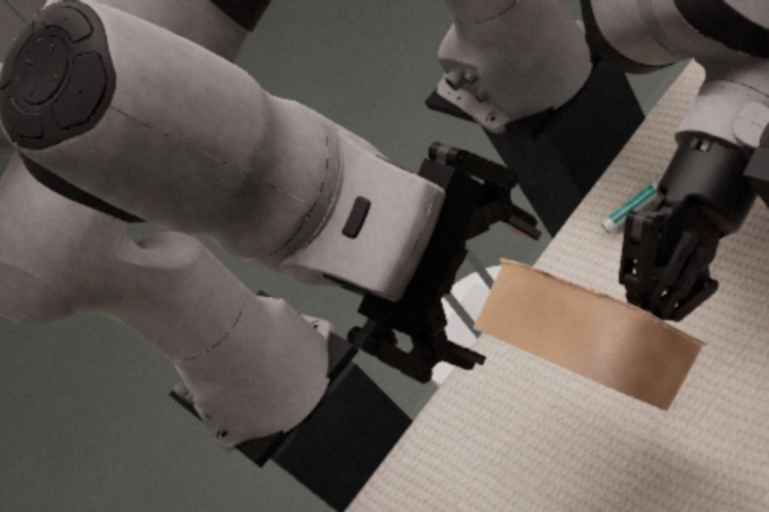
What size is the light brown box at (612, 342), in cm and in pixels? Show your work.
Real size ≈ 15.9 cm
Edge pixels: (490, 290), (686, 374)
Apparent size = √((686 - 490)² + (374 - 290)²) = 213 px
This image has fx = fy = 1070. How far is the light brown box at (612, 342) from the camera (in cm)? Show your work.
Depth = focal length × real size / apparent size = 1070 × 15.9 / 213 = 79.9 cm
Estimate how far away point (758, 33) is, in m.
0.794
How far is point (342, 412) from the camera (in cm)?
121.7
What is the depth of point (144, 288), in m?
1.002
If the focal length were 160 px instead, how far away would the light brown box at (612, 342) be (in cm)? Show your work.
Depth = focal length × real size / apparent size = 160 × 15.9 / 213 = 11.9 cm
